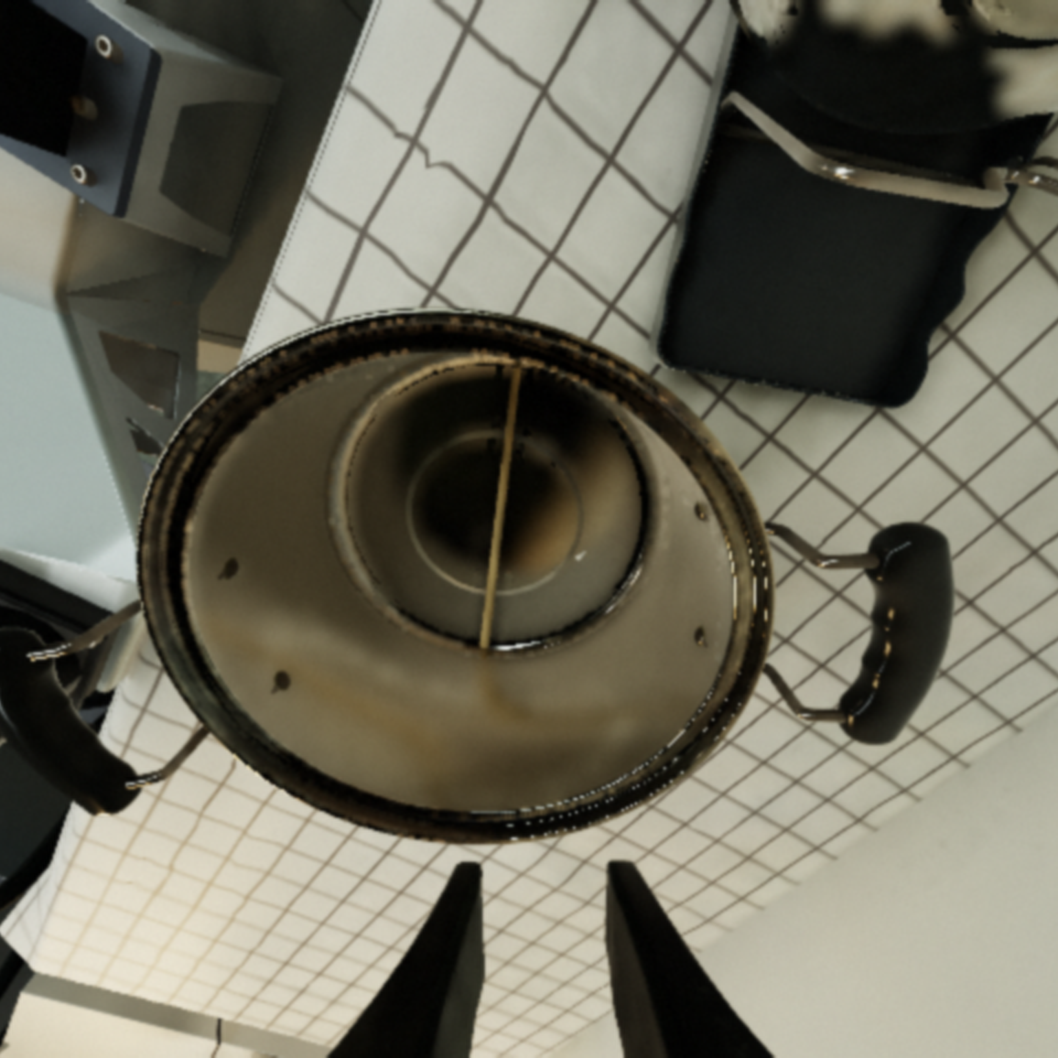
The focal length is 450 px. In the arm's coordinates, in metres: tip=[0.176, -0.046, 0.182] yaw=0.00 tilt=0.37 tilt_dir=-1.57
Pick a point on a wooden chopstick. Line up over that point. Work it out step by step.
Wooden chopstick: pixel (488, 622)
Going straight down, the gripper lands at: (543, 536)
Error right in the picture ≈ -0.038 m
Error up in the picture ≈ -0.060 m
Picture right, in the arm's axes = (cos(yaw), sin(yaw)) = (cos(0.00), sin(0.00)) = (1.000, 0.000)
Picture up, in the arm's axes = (-sin(yaw), cos(yaw)) = (0.000, 1.000)
Move = error right * picture right + error up * picture up = -0.038 * (1.000, 0.000) + (-0.060) * (0.000, 1.000) = (-0.038, -0.060) m
Target = tip + move = (0.176, -0.046) + (-0.038, -0.060) = (0.138, -0.106) m
Distance to move = sqrt((-0.038)^2 + (-0.060)^2) = 0.071 m
Lined up before moving (within 0.02 m)? 0.071 >= 0.02, so no
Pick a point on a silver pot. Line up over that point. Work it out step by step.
Silver pot: pixel (585, 691)
Going straight down, the gripper lands at: (543, 536)
Error right in the picture ≈ 0.024 m
Error up in the picture ≈ -0.074 m
Picture right, in the arm's axes = (cos(yaw), sin(yaw)) = (cos(0.00), sin(0.00)) = (1.000, 0.000)
Picture up, in the arm's axes = (-sin(yaw), cos(yaw)) = (0.000, 1.000)
Move = error right * picture right + error up * picture up = 0.024 * (1.000, 0.000) + (-0.074) * (0.000, 1.000) = (0.024, -0.074) m
Target = tip + move = (0.176, -0.046) + (0.024, -0.074) = (0.200, -0.120) m
Distance to move = sqrt(0.024^2 + (-0.074)^2) = 0.078 m
Lined up before moving (within 0.02 m)? 0.078 >= 0.02, so no
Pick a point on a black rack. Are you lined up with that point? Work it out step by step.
Black rack: pixel (836, 263)
Going straight down, the gripper lands at: (543, 536)
Error right in the picture ≈ 0.145 m
Error up in the picture ≈ 0.151 m
Picture right, in the arm's axes = (cos(yaw), sin(yaw)) = (cos(0.00), sin(0.00)) = (1.000, 0.000)
Picture up, in the arm's axes = (-sin(yaw), cos(yaw)) = (0.000, 1.000)
Move = error right * picture right + error up * picture up = 0.145 * (1.000, 0.000) + 0.151 * (0.000, 1.000) = (0.145, 0.151) m
Target = tip + move = (0.176, -0.046) + (0.145, 0.151) = (0.321, 0.105) m
Distance to move = sqrt(0.145^2 + 0.151^2) = 0.209 m
Lined up (within 0.02 m)? 0.209 >= 0.02, so no
